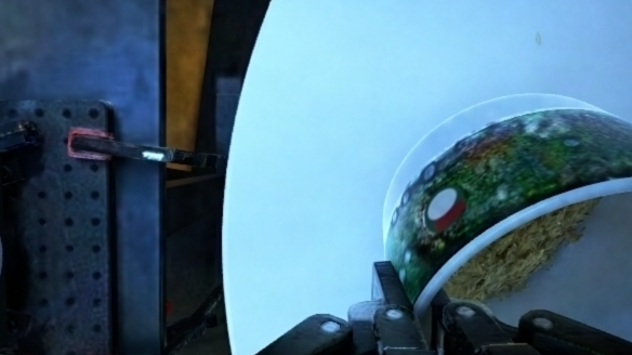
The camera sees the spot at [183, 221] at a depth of 738 millimetres.
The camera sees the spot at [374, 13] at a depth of 253 millimetres.
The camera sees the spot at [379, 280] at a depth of 148 millimetres.
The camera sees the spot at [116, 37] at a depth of 422 millimetres.
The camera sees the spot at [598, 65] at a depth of 252 millimetres.
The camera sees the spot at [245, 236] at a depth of 260 millimetres.
